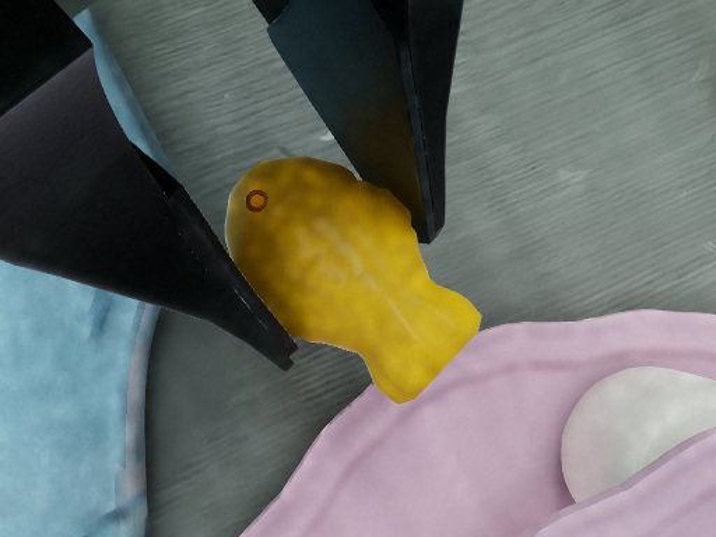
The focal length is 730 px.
Input: Can you tell how far the spot at pixel (313, 88) is from the camera, in cm? Just the number.
Output: 15.6
Input: 37 cm: is the spot at pixel (569, 439) farther than that from the camera? True or false?
Output: false
Input: What is the depth value of the spot at pixel (102, 42), in cm? Just the number.
Output: 24.1
Input: Check: the spot at pixel (357, 151) nearer than 30 cm to camera? True or false?
Output: true
